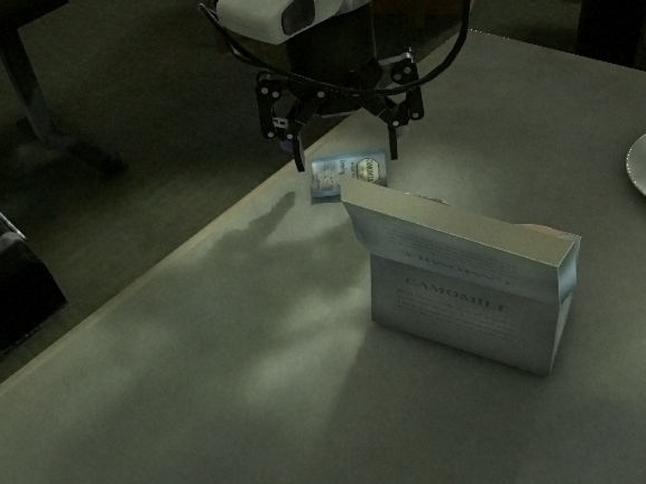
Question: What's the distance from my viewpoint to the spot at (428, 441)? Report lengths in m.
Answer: approximately 0.413 meters

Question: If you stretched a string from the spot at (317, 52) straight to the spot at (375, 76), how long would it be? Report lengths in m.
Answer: approximately 0.067 meters

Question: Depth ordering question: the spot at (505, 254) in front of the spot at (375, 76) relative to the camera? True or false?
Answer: true

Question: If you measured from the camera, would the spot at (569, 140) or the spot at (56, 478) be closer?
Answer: the spot at (56, 478)

